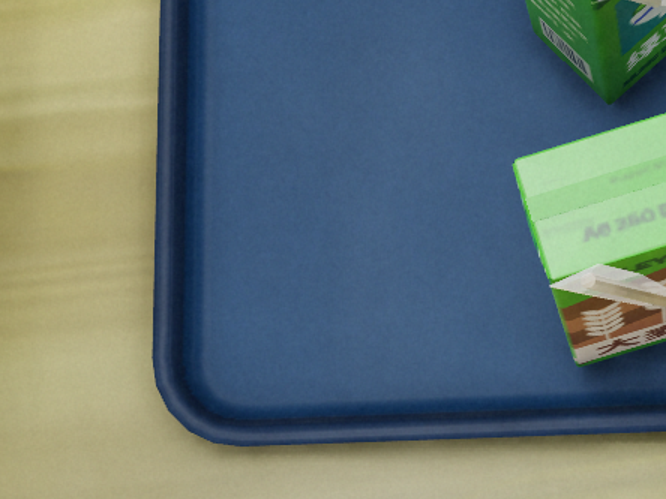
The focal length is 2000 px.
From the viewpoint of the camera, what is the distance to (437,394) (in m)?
0.650

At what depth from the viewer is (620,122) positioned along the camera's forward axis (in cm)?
66.3

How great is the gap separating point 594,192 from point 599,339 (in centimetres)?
7.8

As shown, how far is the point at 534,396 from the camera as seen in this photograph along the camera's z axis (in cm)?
64.4

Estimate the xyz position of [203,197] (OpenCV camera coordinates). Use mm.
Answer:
(-44, -18, 681)

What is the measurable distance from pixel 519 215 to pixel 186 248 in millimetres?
112

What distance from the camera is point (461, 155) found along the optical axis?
0.670 meters

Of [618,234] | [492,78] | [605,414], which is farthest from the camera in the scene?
[492,78]

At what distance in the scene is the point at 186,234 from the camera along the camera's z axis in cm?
67.5

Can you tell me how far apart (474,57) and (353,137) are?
0.050m

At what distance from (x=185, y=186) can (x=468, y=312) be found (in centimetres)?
10.6

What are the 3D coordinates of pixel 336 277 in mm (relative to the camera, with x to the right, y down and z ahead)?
(1, 9, 666)

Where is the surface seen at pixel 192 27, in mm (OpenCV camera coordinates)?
(-49, -77, 695)

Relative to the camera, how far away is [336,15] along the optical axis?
69.0 centimetres

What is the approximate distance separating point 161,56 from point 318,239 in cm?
8.4

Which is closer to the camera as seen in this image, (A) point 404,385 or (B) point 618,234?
(B) point 618,234

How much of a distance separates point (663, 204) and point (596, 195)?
0.019 meters

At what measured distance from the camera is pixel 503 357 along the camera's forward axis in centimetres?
65.0

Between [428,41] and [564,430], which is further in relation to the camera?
[428,41]

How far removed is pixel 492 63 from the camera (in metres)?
0.676

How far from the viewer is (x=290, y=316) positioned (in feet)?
2.182

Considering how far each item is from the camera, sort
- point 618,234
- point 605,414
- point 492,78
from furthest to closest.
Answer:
point 492,78, point 605,414, point 618,234
